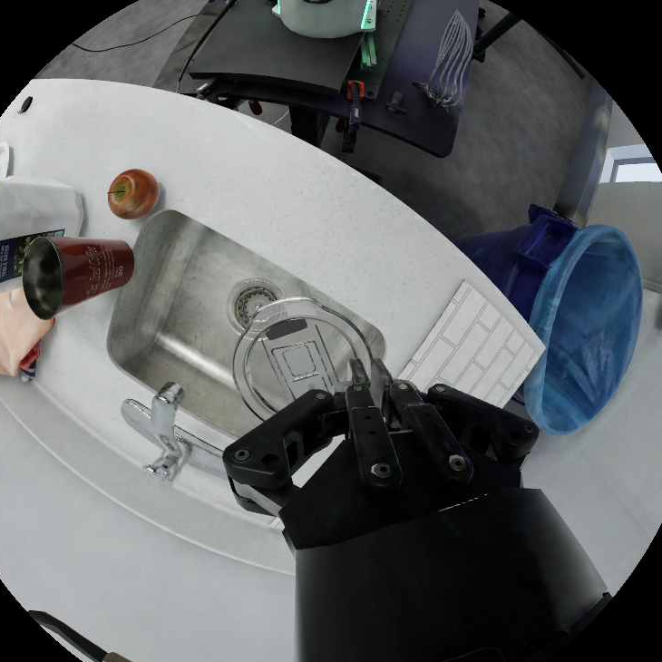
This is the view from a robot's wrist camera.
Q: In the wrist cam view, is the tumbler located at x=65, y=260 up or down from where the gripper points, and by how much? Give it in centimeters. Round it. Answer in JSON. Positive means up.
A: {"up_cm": 9}
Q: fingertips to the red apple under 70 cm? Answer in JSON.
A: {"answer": true}
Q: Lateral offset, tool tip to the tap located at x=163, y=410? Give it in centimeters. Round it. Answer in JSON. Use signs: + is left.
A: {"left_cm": 16}
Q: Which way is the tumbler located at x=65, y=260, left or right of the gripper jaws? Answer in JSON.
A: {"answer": "left"}
